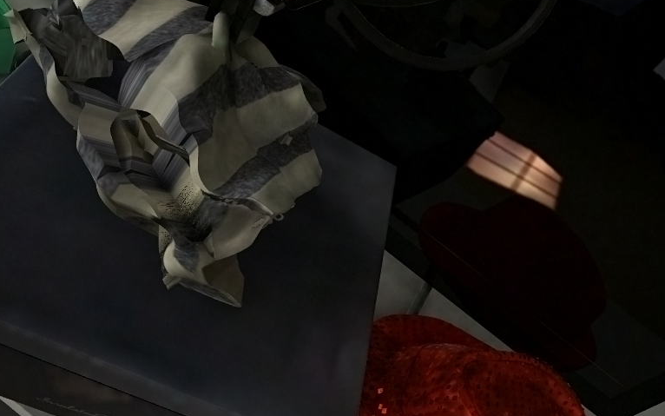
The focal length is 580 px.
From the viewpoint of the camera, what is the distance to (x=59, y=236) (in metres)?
0.349

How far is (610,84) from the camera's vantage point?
1.429 ft

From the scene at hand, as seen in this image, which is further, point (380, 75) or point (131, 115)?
point (380, 75)

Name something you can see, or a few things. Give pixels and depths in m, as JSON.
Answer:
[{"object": "grey striped cloth", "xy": [230, 122], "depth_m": 0.344}]

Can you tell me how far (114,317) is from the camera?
339 mm

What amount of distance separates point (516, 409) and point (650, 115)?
0.255 m

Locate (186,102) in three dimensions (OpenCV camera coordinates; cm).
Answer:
(-7.9, -5.7, 31.3)

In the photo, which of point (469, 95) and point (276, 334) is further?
point (469, 95)

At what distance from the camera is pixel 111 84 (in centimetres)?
43.0

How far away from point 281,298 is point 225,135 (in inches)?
5.07

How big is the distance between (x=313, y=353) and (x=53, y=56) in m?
0.265

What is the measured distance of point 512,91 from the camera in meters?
0.469

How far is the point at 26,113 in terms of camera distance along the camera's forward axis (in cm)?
38.3

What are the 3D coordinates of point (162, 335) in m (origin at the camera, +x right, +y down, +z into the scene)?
(-0.101, 0.076, 0.347)

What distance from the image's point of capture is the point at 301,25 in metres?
0.516

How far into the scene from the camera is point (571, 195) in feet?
1.627

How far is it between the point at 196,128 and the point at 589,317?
0.427m

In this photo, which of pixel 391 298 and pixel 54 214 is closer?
pixel 54 214
